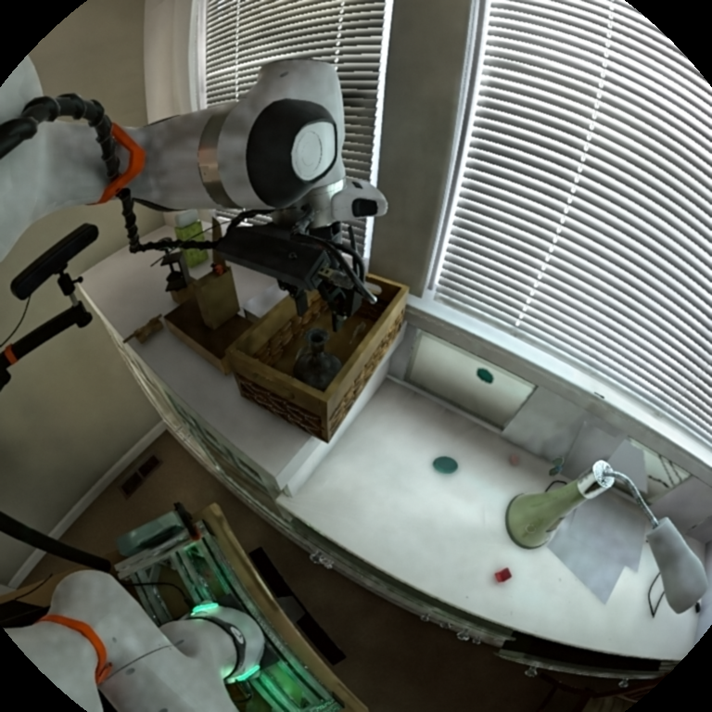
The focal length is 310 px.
Q: What's the range from the camera to the leaning paper sheet at <540, 421>? Measure in cm. Just the number.
A: 63.3
Q: Report the depth value at the green desk lamp at <533, 513>. Measure in cm. Just the number.
A: 50.8
Q: Which is farther from the spot the photo was taken from, point <189, 428> or point <247, 324>?
A: point <189, 428>
